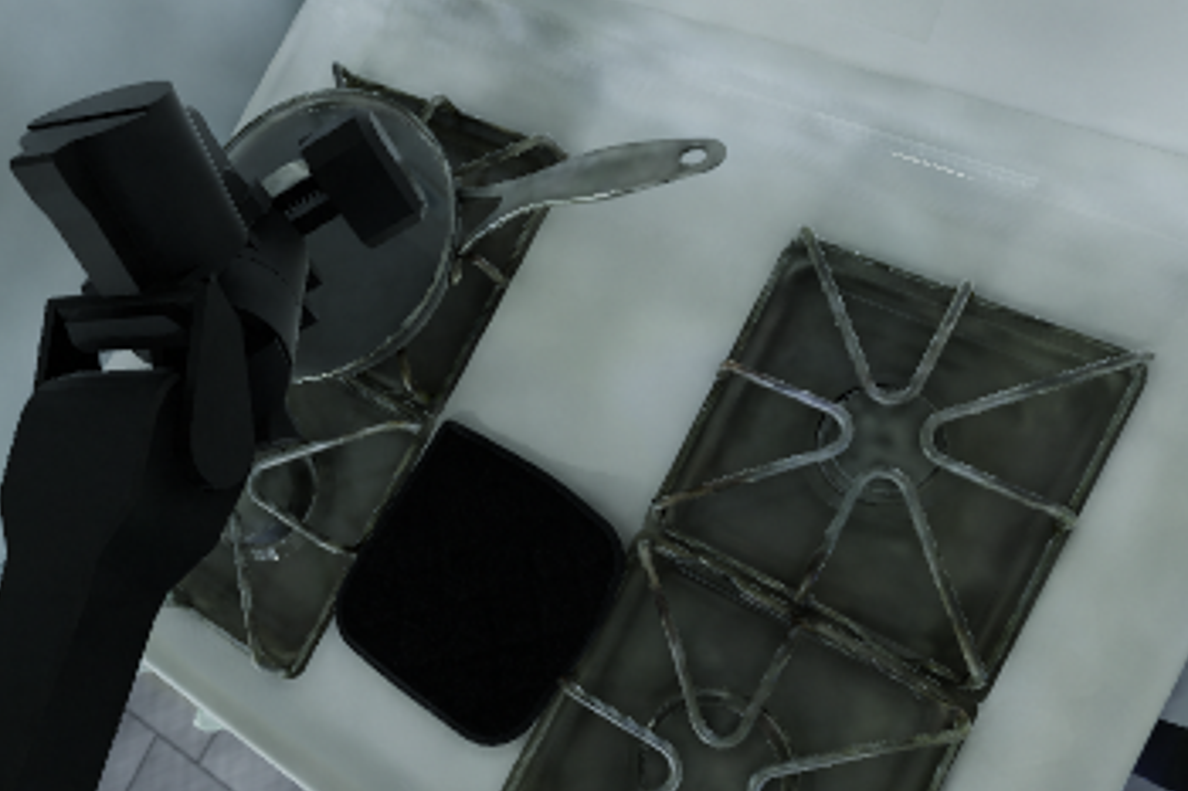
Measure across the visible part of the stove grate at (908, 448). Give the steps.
Actual size ≈ 21.3 cm
Opposite edges: (726, 360), (1072, 528)
Size in the image = √((1072 − 726)² + (528 − 360)²) = 385 px
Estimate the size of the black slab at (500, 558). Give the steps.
Actual size ≈ 17.9 cm
Opposite edges: (411, 697), (553, 478)
Size in the image = √((553 − 411)² + (697 − 478)²) = 261 px
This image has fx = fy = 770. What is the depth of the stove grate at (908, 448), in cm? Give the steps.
Depth = focal length × actual size / size in the image = 770 × 21.3 / 385 = 42.6 cm
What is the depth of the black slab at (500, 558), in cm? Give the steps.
Depth = focal length × actual size / size in the image = 770 × 17.9 / 261 = 52.8 cm
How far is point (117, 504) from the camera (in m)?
0.255
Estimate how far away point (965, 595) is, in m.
0.466
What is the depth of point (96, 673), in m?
0.253
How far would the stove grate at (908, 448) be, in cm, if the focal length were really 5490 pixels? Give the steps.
Depth = focal length × actual size / size in the image = 5490 × 21.3 / 385 = 303.7 cm
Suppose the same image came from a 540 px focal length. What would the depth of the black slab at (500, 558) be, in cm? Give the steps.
Depth = focal length × actual size / size in the image = 540 × 17.9 / 261 = 37.0 cm
